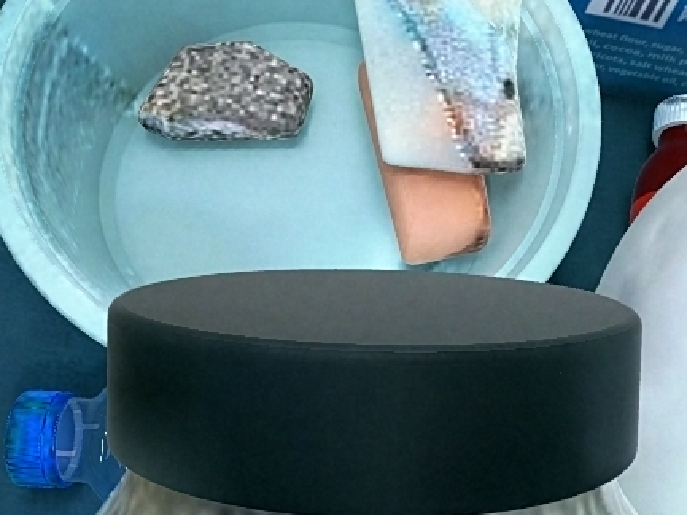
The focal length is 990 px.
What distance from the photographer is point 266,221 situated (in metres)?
0.496

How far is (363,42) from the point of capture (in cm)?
47.1

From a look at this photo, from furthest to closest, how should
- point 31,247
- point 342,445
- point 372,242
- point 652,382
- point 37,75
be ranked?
point 372,242 → point 37,75 → point 31,247 → point 652,382 → point 342,445

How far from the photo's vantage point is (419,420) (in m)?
0.095

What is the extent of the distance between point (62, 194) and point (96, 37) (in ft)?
0.259

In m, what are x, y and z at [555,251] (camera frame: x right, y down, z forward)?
(0.085, -0.002, 0.395)

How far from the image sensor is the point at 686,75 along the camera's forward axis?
506 mm

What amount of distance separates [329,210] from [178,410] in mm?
400

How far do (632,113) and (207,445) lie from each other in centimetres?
47.4

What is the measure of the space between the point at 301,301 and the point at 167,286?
21mm

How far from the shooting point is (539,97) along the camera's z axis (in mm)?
452

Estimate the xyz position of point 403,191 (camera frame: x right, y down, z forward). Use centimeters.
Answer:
(2.7, -3.0, 45.6)

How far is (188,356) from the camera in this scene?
0.331ft

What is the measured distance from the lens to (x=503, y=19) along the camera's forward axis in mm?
463

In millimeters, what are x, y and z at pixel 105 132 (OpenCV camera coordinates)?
(-116, -61, 498)

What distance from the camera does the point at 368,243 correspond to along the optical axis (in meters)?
0.493

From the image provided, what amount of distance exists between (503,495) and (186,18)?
44.6cm

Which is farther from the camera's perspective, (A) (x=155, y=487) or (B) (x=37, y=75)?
(B) (x=37, y=75)

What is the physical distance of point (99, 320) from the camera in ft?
1.235

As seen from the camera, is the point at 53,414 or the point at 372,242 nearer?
the point at 53,414

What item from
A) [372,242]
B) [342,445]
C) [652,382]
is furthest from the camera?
[372,242]

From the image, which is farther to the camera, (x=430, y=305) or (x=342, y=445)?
(x=430, y=305)
